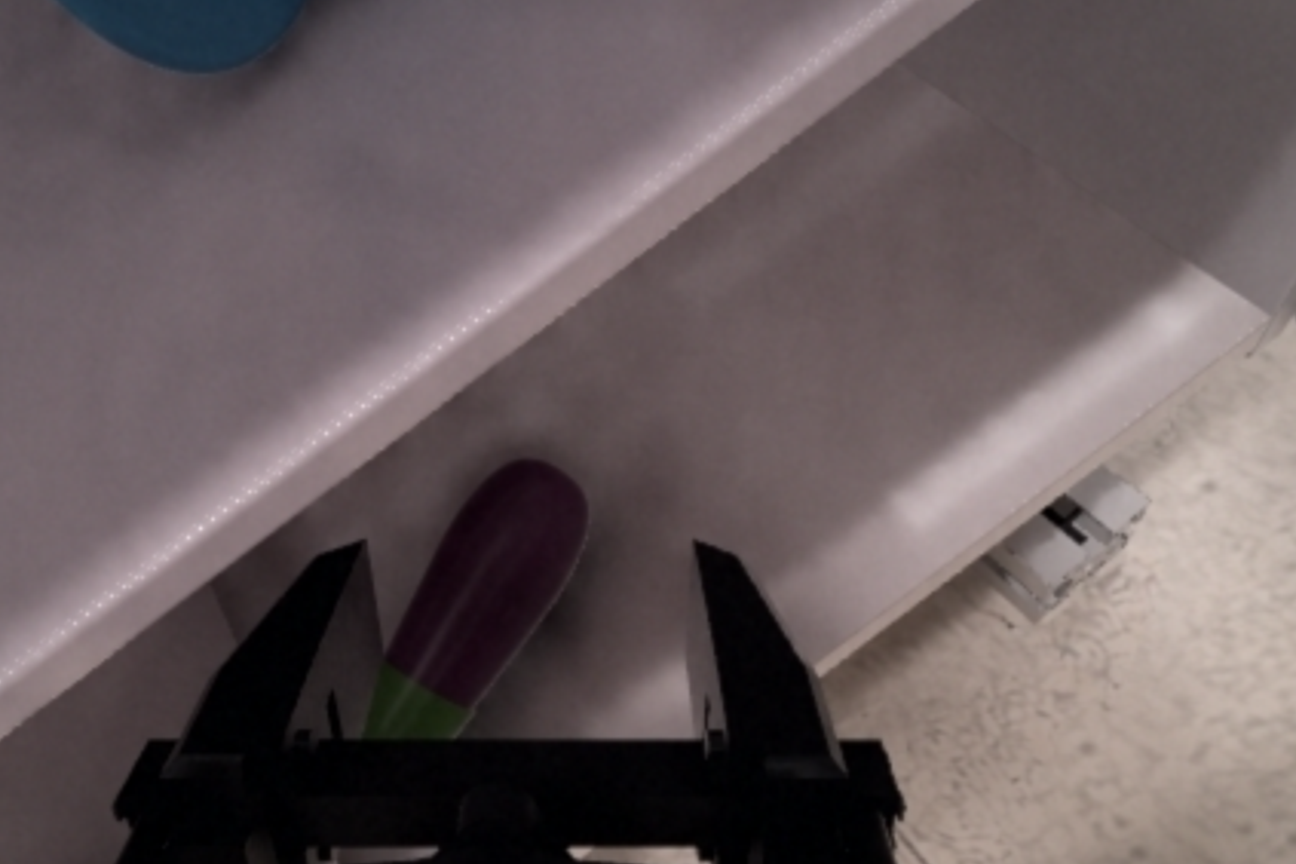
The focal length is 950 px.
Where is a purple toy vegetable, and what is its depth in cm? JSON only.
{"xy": [510, 589], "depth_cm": 20.2}
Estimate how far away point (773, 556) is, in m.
0.21
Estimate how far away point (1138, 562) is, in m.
0.30
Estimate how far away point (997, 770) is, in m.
0.29
